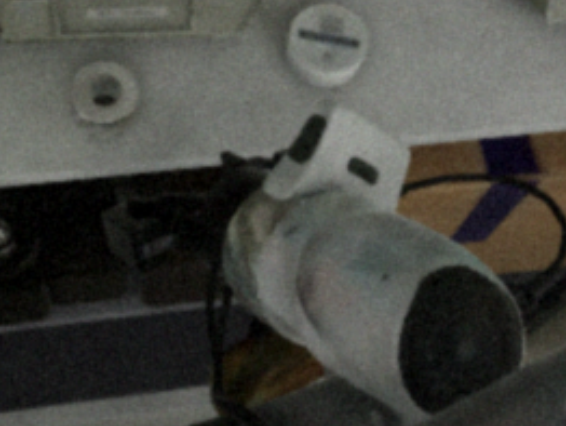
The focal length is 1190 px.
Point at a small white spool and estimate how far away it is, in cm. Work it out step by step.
Position in the image: (85, 111)
Endpoints: (104, 60), (104, 137)
Apparent size = 137 - 60 = 77 px
Actual size ≈ 6.0 cm
Distance from the camera = focal length * actual size / apparent size = 1190 * 6.0 / 77 = 92.7 cm
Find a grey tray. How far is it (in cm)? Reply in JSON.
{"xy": [193, 11], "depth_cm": 90.4}
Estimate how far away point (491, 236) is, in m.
1.23
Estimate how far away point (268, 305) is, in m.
0.63
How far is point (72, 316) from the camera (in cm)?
129.0
